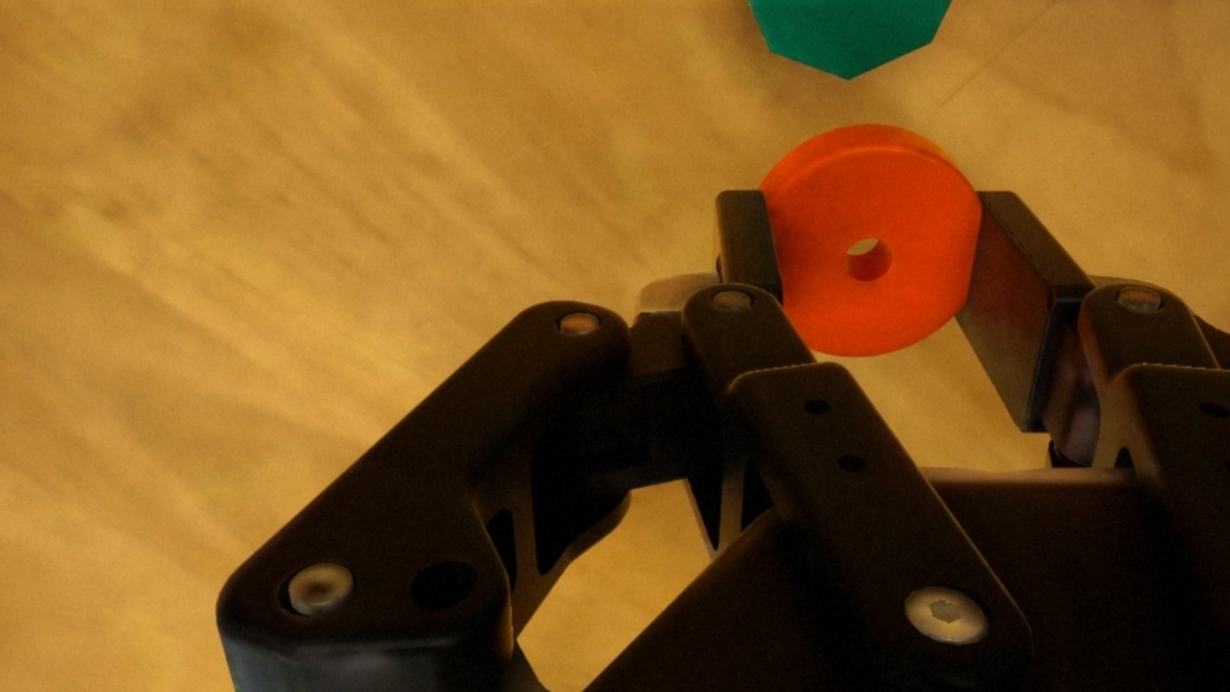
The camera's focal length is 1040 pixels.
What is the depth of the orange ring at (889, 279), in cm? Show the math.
True size ≈ 3.7 cm
Edge pixels: (853, 125), (902, 348)
Size in the image = √((902 − 853)² + (348 − 125)²) = 228 px
Distance from the camera = focal length × true size / size in the image = 1040 × 3.7 / 228 = 16.9 cm
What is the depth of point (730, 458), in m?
0.107
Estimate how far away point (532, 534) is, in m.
0.110
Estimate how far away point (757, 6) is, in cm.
18.0
